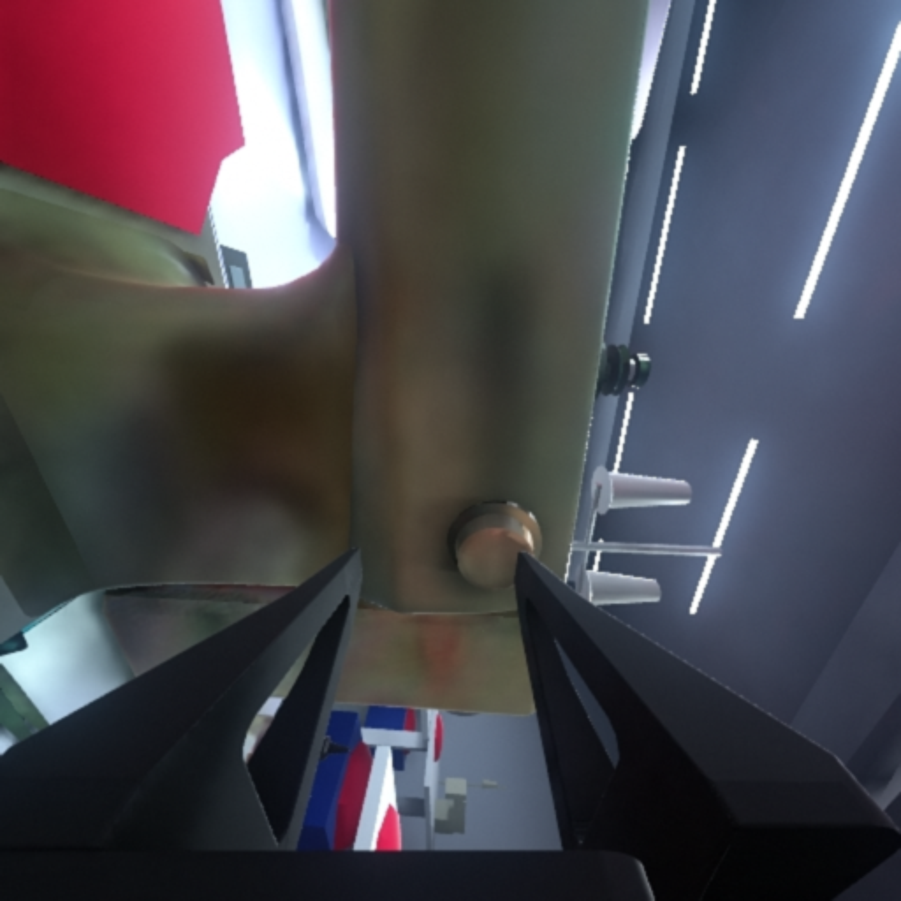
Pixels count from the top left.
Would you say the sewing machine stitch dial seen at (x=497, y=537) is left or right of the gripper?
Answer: right
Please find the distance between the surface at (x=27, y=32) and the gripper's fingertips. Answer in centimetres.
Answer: 27.2
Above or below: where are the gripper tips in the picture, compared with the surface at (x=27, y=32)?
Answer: Below
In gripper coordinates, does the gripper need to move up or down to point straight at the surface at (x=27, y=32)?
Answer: up
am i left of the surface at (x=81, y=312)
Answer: No
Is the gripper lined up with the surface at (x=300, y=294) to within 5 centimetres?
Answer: No
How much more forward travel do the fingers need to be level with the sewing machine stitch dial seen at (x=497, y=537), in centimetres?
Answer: 1.0
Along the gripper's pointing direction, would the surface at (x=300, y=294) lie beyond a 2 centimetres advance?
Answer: Yes
